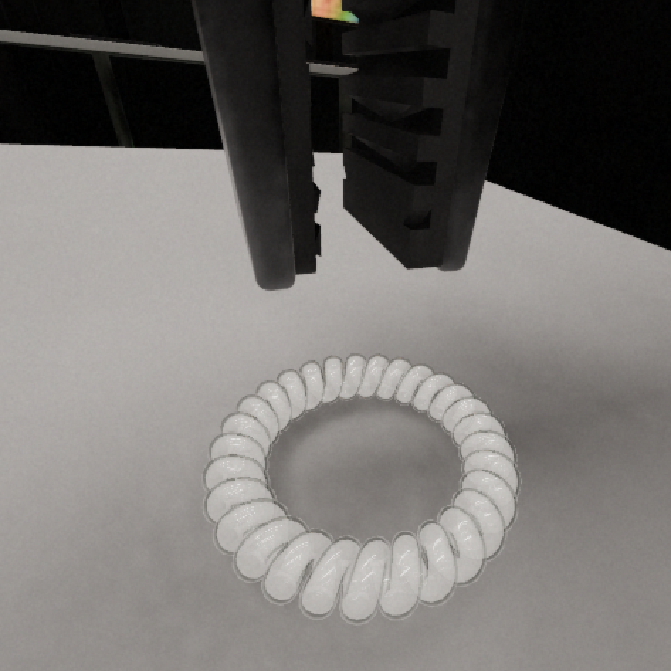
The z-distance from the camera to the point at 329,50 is 1309 millimeters.
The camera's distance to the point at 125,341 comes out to 108 millimeters.
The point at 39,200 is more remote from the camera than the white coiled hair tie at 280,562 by 172 millimeters.
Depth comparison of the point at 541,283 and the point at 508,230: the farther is the point at 508,230.
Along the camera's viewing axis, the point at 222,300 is 127 millimeters out.
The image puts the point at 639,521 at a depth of 55 millimeters.
